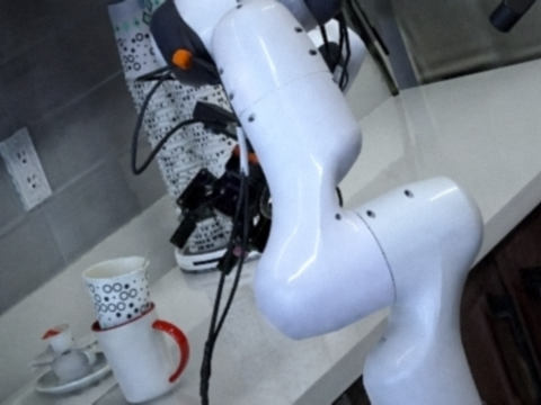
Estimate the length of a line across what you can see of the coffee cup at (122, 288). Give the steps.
True span ≈ 7.9 cm
Endpoints: (91, 300), (148, 279)
Span in the image = √((148 − 91)² + (300 − 279)²) = 61 px
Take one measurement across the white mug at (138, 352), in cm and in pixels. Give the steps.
True span ≈ 10.9 cm
Endpoints: (110, 367), (181, 331)
Span in the image = √((181 − 110)² + (367 − 331)²) = 80 px
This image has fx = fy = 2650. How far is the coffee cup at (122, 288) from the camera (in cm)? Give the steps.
Depth = focal length × true span / span in the image = 2650 × 7.9 / 61 = 343.2 cm
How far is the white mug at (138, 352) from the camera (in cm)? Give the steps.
Depth = focal length × true span / span in the image = 2650 × 10.9 / 80 = 361.1 cm
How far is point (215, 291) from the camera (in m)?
3.897
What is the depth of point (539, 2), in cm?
466.6
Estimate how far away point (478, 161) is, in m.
4.104
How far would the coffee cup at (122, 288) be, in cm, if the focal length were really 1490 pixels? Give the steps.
Depth = focal length × true span / span in the image = 1490 × 7.9 / 61 = 193.0 cm
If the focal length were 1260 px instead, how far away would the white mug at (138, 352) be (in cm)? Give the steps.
Depth = focal length × true span / span in the image = 1260 × 10.9 / 80 = 171.7 cm
